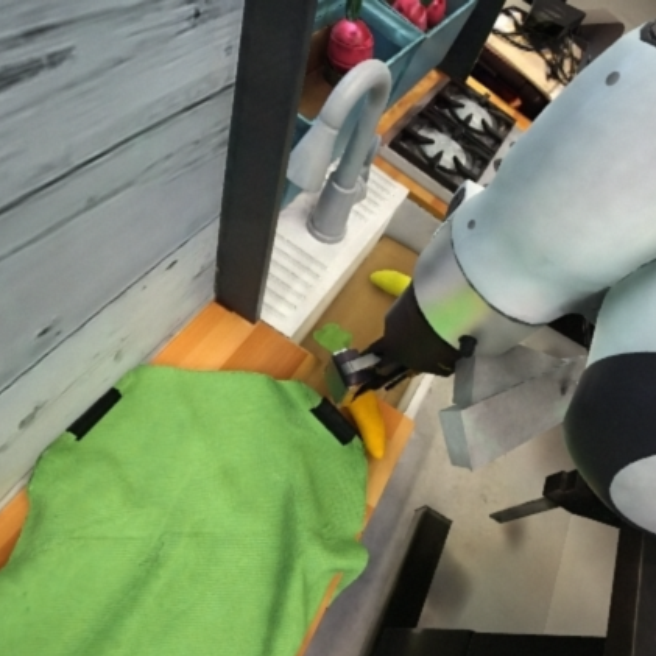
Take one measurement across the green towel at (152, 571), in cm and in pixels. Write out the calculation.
Physical size ≈ 22.2 cm
Endpoints: (28, 512), (302, 643)
Apparent size = √((302 - 28)² + (643 - 512)²) = 304 px
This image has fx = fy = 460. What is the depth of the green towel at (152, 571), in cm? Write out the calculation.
Depth = focal length · physical size / apparent size = 460 · 22.2 / 304 = 33.6 cm
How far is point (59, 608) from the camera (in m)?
0.318
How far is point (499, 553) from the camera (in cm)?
110.4
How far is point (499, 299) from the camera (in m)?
0.249
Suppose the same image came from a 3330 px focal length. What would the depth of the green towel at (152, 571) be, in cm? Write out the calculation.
Depth = focal length · physical size / apparent size = 3330 · 22.2 / 304 = 243.2 cm
